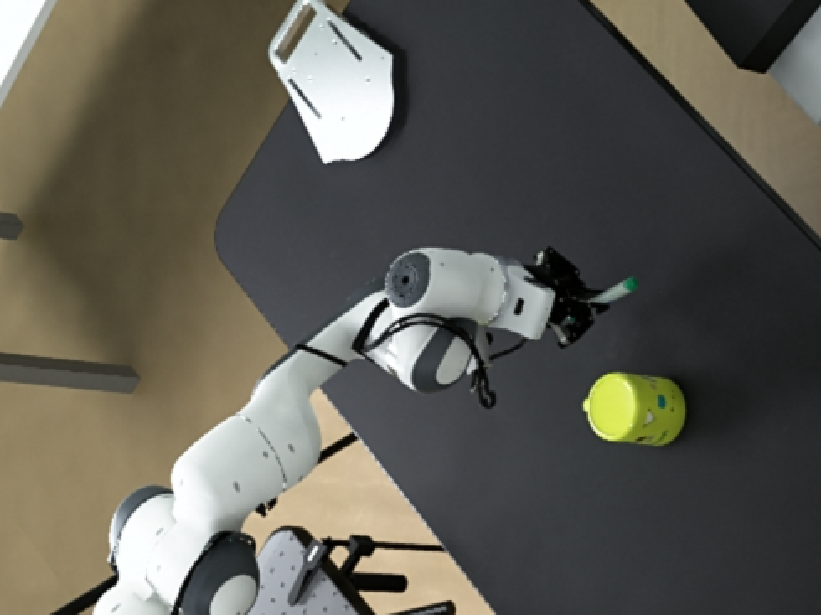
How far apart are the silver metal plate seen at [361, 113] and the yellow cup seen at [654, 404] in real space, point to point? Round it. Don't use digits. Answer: seventy-three centimetres
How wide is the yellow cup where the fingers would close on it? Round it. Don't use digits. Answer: eight centimetres
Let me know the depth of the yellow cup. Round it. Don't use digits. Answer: three hundred ninety-six centimetres
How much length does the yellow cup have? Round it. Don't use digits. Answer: thirteen centimetres
